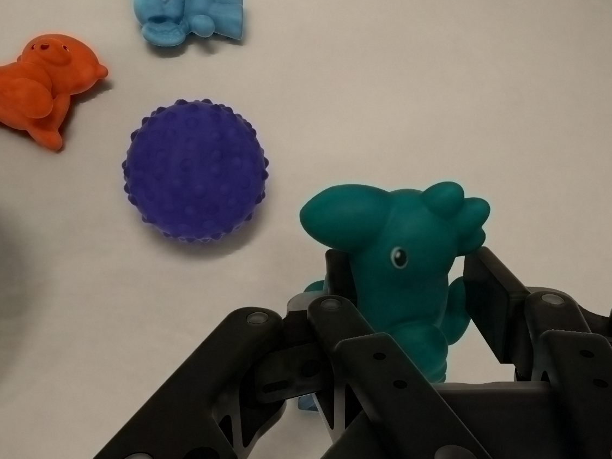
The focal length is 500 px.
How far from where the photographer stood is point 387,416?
7.9 centimetres

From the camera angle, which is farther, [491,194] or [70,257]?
[491,194]

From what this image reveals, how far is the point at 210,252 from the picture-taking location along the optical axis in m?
0.320

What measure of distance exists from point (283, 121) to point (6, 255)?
21.0 centimetres

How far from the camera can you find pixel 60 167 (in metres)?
0.331

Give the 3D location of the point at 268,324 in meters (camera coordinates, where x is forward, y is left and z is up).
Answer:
(0.115, 0.009, -0.022)

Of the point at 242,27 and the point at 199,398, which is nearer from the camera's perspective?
the point at 199,398

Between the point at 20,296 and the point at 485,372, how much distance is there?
11.25 inches

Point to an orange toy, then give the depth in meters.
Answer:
(43, 65), 0.330 meters

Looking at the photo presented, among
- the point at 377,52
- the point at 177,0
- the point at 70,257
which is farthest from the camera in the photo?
the point at 377,52

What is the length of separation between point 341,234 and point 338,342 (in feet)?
0.152

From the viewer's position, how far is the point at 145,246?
1.032ft

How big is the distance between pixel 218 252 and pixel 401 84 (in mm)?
221

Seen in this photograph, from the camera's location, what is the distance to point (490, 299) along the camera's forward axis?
145 millimetres

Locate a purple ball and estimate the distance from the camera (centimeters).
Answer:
(189, 195), 26.4 centimeters

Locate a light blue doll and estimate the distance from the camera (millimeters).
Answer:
[204, 19], 375 millimeters

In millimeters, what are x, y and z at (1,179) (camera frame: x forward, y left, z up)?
(319, 198, 32)

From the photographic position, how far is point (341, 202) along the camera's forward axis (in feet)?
0.476

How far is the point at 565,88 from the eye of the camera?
0.460 meters

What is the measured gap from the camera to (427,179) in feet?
1.250
